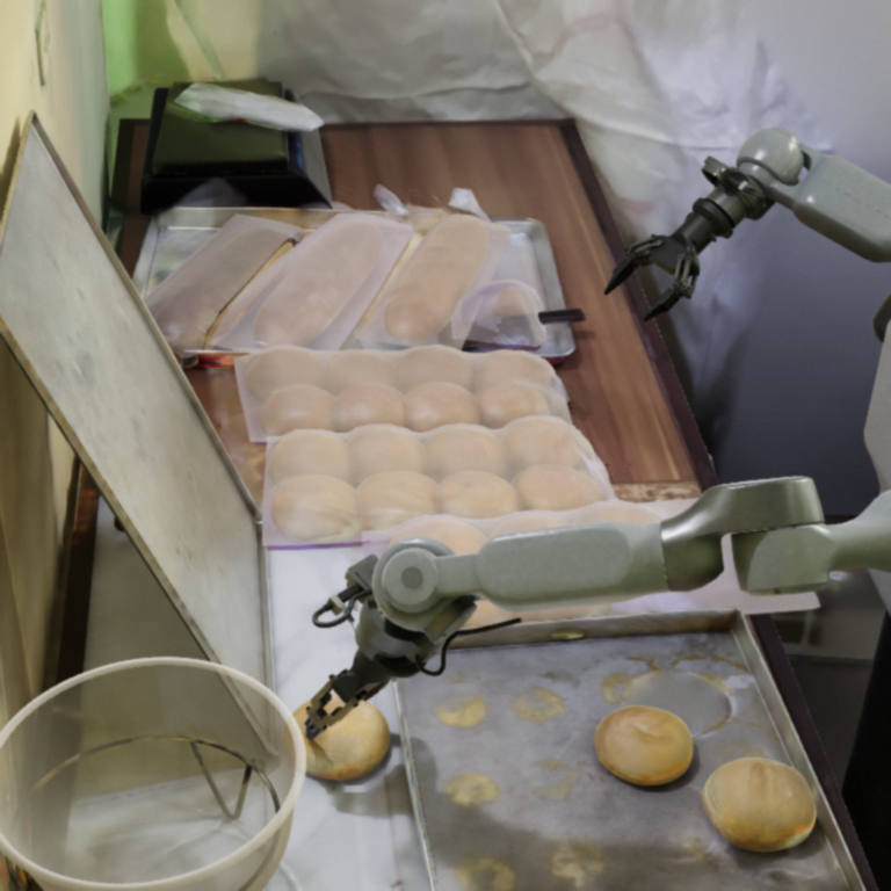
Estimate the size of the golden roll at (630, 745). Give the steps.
Physical span ≈ 11.0 cm
Endpoints: (595, 745), (692, 745)
Apparent span = 692 - 595 = 97 px
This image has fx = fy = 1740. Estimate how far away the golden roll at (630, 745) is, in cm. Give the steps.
Distance = focal length · physical span / apparent span = 1740 · 11.0 / 97 = 197.3 cm
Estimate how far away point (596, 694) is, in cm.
207.8
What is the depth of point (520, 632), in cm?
213.8
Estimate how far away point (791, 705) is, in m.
2.079
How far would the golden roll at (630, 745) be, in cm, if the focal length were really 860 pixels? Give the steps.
Distance = focal length · physical span / apparent span = 860 · 11.0 / 97 = 97.5 cm
